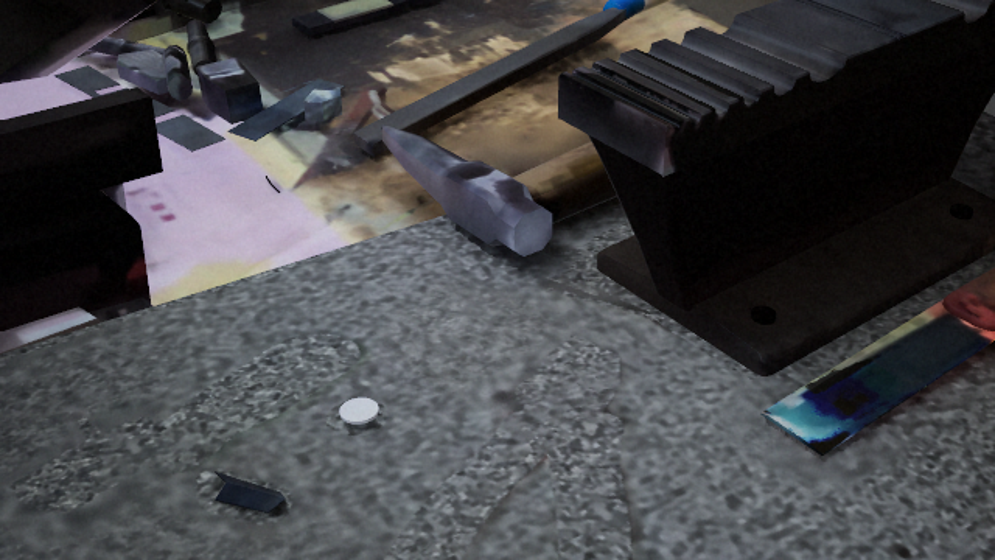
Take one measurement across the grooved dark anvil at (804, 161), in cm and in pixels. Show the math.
True size: about 13.9 cm
Endpoints: (754, 8), (859, 325)
Size in pixels = sqrt((859 - 754)^2 + (325 - 8)^2) = 334 px
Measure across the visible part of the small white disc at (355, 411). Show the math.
True size: about 1.6 cm
Endpoints: (338, 411), (378, 411)
Size in pixels = 378 - 338 = 40 px
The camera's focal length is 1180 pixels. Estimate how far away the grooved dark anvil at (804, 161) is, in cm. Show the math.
Depth = focal length * true size / size in pixels = 1180 * 13.9 / 334 = 49.1 cm
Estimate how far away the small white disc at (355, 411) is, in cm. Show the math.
Depth = focal length * true size / size in pixels = 1180 * 1.6 / 40 = 47.2 cm
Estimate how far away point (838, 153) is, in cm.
50.0
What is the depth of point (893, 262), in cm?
52.4
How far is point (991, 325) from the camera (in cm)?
48.4
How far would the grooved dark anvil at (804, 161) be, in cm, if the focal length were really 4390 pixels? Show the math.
Depth = focal length * true size / size in pixels = 4390 * 13.9 / 334 = 182.7 cm
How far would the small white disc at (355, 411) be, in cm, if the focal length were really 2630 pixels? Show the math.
Depth = focal length * true size / size in pixels = 2630 * 1.6 / 40 = 105.2 cm
